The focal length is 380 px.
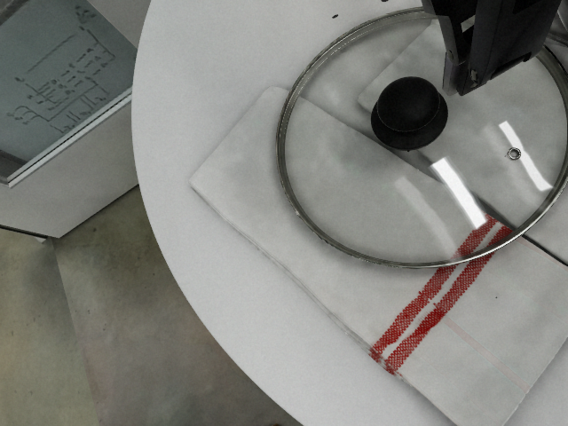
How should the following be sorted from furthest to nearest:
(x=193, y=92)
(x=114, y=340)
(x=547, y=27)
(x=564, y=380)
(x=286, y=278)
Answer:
(x=114, y=340), (x=193, y=92), (x=286, y=278), (x=564, y=380), (x=547, y=27)

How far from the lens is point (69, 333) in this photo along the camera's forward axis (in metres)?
1.278

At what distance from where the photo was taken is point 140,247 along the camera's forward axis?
50.20 inches

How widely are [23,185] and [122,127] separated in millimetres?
341

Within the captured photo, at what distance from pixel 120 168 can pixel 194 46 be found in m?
0.900

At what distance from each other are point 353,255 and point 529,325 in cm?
13.1

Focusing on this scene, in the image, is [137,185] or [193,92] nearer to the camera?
[193,92]

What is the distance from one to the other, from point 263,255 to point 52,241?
1357 mm

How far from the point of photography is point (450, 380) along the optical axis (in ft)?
0.890

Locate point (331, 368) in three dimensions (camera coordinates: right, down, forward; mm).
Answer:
(39, 128, 311)

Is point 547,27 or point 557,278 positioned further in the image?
point 557,278

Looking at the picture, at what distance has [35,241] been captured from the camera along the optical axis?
1445mm

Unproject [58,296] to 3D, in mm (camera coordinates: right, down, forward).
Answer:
(-798, 296, 1337)

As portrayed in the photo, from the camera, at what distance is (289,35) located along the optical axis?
41.5cm

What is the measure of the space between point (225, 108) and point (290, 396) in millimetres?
295

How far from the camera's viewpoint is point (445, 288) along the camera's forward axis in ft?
0.961

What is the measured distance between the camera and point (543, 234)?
0.280 metres

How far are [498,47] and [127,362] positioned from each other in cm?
129.1

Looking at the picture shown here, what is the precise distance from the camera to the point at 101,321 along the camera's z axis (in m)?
1.247

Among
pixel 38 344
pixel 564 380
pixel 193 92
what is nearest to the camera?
pixel 564 380

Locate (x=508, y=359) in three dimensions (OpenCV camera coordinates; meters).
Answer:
(0.156, 0.102, 0.262)

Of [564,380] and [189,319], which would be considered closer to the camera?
[564,380]

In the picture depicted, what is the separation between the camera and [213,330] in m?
0.353
